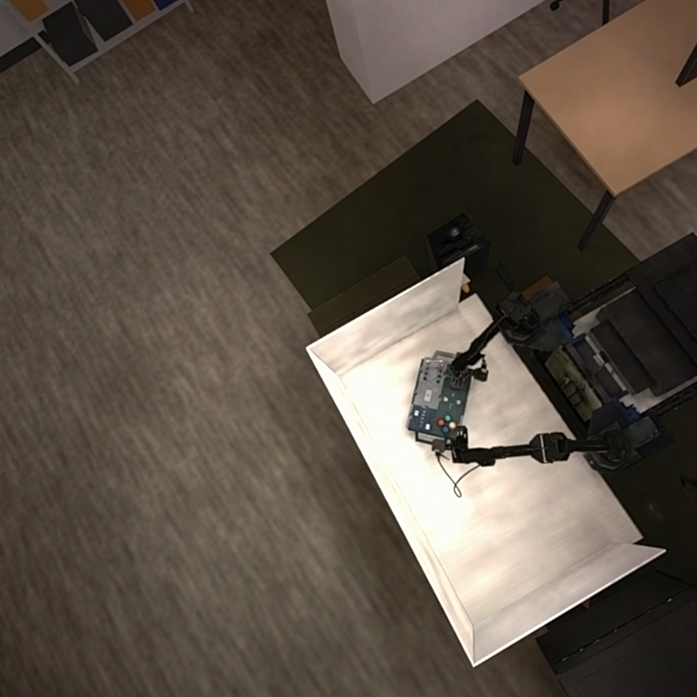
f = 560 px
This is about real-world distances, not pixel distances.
The distance separating pixel <503, 520> and pixel <545, 332> is roughly 0.8 m.
Seen from the camera, pixel <503, 520> lies at a depth of 2.3 m.
The picture puts pixel <667, 298> at a depth of 2.2 m.
Pixel <346, 380> has a depth from the camera of 2.5 m.
